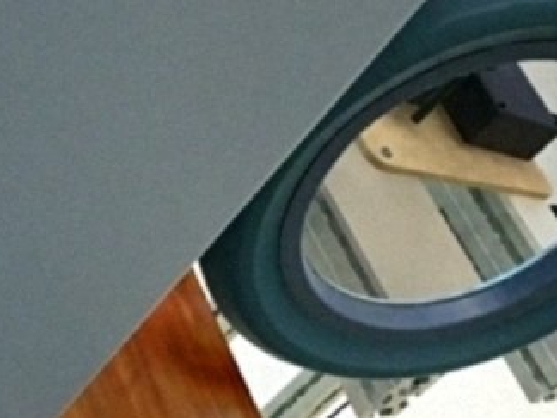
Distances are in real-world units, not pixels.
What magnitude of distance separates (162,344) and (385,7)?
13.02 inches

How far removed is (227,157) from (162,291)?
0.07m

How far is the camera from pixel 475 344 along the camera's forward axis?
490 millimetres

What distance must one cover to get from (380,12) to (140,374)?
315 mm

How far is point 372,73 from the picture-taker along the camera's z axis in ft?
1.14

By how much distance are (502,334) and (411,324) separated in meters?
0.05

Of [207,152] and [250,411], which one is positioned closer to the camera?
[207,152]

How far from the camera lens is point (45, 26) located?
0.807 ft

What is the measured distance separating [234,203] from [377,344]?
16.2 centimetres

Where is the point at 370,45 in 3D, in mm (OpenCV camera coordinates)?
(27, -47, 301)

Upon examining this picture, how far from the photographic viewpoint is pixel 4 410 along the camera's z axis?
0.39 m

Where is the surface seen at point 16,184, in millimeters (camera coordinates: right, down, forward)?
(-70, -6, 286)

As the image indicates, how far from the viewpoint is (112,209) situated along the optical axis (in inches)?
12.32

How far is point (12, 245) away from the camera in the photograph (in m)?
0.31

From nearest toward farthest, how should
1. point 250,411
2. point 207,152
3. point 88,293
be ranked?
point 207,152
point 88,293
point 250,411

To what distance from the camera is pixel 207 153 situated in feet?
1.02

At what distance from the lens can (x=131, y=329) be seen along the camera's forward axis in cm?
37.6

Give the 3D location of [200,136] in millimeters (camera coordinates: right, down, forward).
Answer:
(-22, -21, 302)

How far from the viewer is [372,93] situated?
1.170 ft

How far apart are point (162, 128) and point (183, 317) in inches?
12.78

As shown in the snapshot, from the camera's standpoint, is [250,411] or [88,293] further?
[250,411]

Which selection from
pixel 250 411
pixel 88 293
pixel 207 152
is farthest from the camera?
pixel 250 411

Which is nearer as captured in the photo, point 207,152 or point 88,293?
point 207,152
